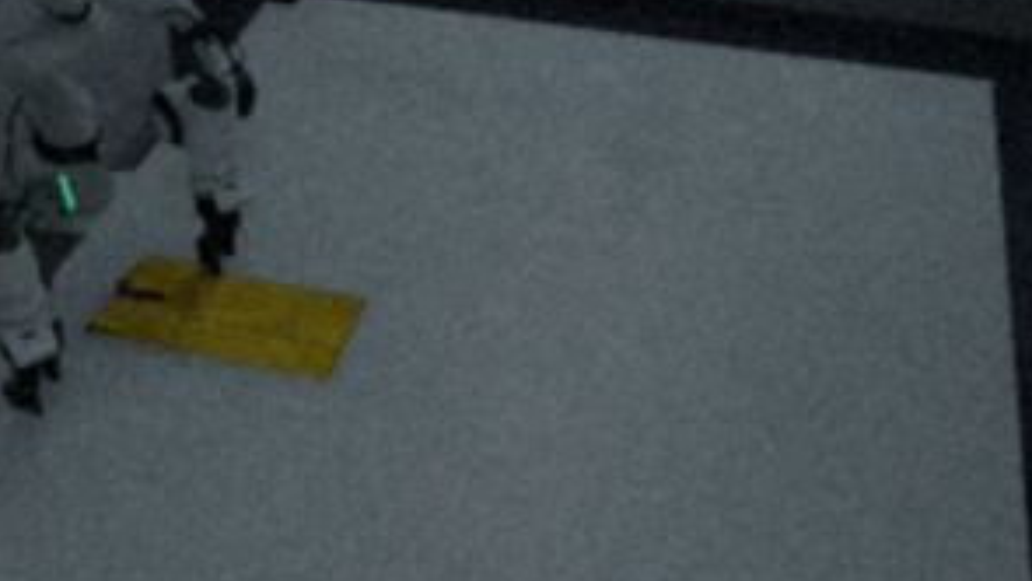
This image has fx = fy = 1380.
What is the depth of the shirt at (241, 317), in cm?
240.6
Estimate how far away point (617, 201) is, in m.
2.557
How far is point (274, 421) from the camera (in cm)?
212.3
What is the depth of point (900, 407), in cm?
212.1
